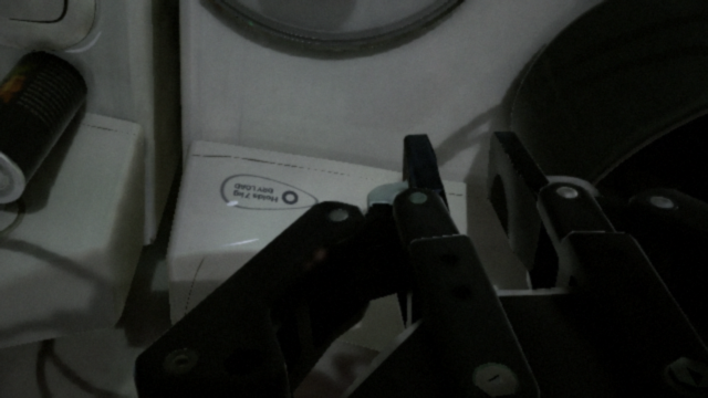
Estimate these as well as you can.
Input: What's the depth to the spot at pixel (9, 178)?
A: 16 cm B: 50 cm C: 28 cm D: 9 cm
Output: C: 28 cm
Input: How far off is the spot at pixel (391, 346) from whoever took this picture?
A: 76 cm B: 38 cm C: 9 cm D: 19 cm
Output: C: 9 cm
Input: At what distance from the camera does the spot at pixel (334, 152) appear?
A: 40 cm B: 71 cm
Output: A: 40 cm
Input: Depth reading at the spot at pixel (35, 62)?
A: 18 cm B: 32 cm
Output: B: 32 cm
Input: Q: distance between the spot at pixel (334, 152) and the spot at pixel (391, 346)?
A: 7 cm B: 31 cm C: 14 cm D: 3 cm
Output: B: 31 cm
